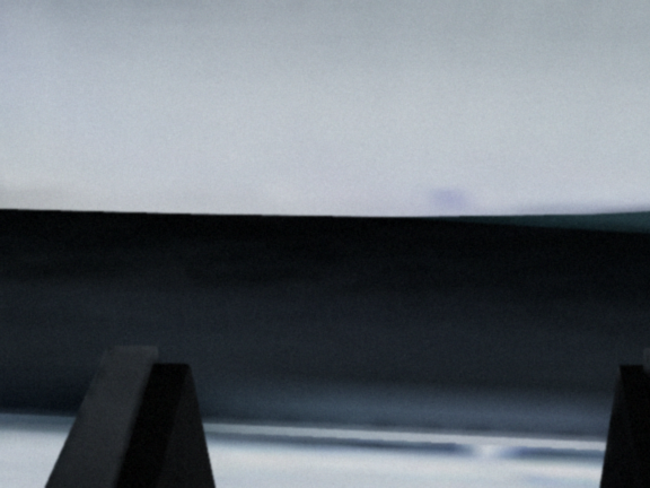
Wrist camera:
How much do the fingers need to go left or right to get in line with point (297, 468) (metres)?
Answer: From here, 0.020 metres to the left.
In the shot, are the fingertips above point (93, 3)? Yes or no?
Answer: No.
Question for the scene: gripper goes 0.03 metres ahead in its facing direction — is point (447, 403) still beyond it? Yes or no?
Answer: yes
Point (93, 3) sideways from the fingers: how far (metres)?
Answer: 0.051 metres to the left, roughly.
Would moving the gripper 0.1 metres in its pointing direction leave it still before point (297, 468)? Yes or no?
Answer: no
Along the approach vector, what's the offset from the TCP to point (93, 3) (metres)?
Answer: About 0.089 metres.
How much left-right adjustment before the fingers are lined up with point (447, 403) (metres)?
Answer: My estimate is 0.005 metres to the right.
